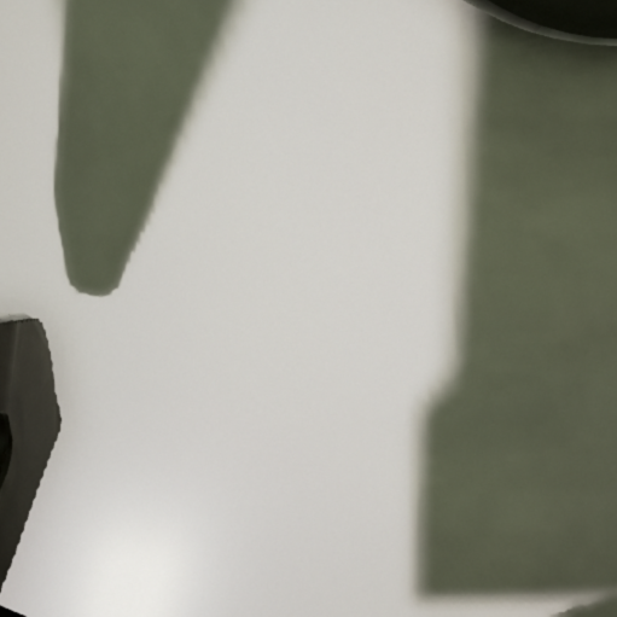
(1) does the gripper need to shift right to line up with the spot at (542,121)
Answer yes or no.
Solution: Yes
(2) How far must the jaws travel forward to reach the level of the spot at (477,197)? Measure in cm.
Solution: The forward offset of the spot at (477,197) from the gripper's fingertips along the tool axis is 1.2 cm.
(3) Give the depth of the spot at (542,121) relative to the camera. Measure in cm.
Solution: The spot at (542,121) is at a depth of 9.8 cm.
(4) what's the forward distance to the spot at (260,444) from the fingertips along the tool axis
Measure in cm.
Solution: The approach-axis offset between the TCP and the spot at (260,444) is 1.2 cm.
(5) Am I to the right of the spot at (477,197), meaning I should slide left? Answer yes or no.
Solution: No
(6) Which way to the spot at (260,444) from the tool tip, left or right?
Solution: To reach the spot at (260,444), the hand has to go left.
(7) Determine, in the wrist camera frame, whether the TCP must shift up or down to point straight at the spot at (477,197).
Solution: To aim directly at the spot at (477,197), the end effector must shift, in its own camera frame, up.
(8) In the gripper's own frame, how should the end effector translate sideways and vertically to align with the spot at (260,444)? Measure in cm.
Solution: To center the spot at (260,444) on the tool axis, the gripper moves 1.4 cm to the left and 1.7 cm down.
